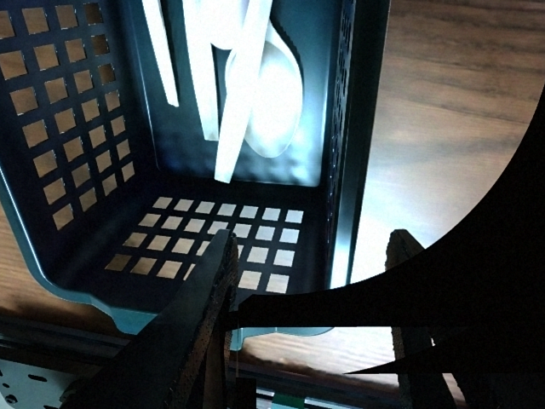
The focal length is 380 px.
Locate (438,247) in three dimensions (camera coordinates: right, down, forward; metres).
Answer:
(0.007, 0.002, 0.017)

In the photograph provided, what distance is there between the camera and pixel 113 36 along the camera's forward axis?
0.17 metres

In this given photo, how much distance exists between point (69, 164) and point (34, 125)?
0.305 feet

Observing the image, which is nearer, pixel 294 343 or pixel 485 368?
pixel 485 368

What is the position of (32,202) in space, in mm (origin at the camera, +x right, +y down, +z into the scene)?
(-90, -1, 147)

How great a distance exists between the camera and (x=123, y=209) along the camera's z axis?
197 millimetres

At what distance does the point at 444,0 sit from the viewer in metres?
0.15

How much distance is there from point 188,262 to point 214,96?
81 millimetres

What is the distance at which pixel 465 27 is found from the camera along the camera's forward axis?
15.8 cm

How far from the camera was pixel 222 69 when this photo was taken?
0.18 metres

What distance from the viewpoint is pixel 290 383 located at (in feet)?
0.96

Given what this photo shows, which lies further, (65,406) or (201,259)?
(201,259)

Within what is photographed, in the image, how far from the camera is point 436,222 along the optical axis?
0.21 meters

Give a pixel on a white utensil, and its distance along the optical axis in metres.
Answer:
[255, 8], 0.148 metres

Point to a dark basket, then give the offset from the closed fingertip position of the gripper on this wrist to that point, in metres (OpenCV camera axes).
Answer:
[160,141], offset (-0.073, -0.046, 0.094)

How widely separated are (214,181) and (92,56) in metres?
0.08

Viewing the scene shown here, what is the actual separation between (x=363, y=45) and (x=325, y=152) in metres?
0.10

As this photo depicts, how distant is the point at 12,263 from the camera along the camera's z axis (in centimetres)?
29.9

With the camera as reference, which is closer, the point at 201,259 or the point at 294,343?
the point at 201,259
